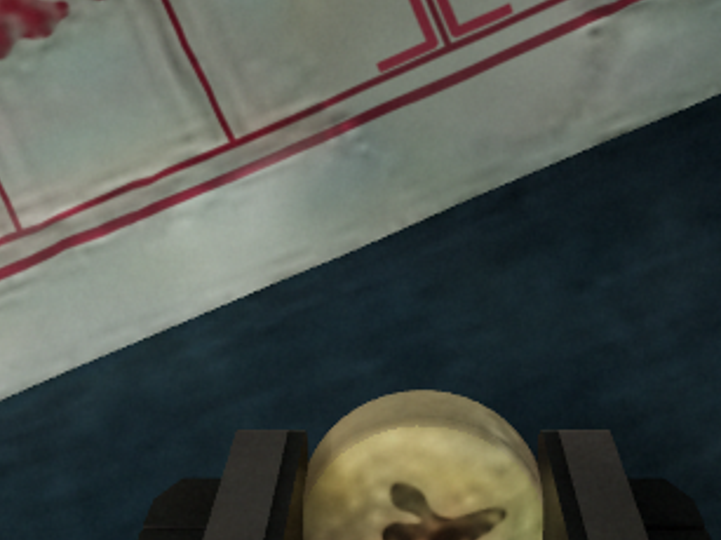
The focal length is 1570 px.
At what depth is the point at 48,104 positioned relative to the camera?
7.70 inches

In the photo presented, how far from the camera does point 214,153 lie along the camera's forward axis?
0.196 m

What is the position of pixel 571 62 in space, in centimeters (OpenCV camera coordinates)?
(2.6, -2.6, 19.3)

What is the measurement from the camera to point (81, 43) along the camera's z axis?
0.193m

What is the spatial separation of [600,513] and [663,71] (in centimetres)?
7.6

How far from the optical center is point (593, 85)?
19.4 cm

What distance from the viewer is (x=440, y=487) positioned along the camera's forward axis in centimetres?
15.0

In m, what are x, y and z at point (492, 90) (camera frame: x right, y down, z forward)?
(0.016, -0.022, 0.194)

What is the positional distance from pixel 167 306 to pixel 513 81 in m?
0.052

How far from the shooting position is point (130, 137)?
0.644 ft

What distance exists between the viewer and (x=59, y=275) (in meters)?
0.202

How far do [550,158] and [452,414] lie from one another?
0.180ft

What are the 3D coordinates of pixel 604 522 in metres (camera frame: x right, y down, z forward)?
(0.021, 0.021, 0.133)

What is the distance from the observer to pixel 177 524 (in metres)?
0.142

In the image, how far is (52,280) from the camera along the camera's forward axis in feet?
0.664
